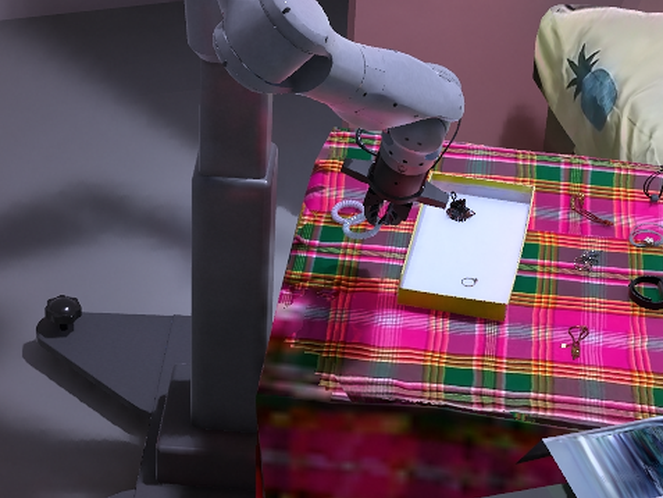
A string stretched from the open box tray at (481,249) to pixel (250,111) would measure 0.39 meters.
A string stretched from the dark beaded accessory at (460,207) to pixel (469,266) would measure 0.12 meters.
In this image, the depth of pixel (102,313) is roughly 3.71 meters.
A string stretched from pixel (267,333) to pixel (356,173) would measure 0.54 meters.
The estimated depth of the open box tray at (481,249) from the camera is 2.97 meters.
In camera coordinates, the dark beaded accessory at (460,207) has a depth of 3.01 meters.
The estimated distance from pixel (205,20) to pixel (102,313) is 0.97 meters.
